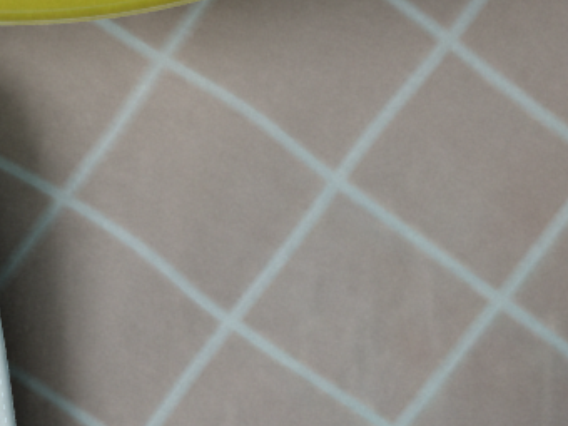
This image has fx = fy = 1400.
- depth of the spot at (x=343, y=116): 307 millimeters.
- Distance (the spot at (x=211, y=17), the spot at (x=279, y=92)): 22 millimeters.
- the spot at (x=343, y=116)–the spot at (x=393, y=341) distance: 54 millimeters.
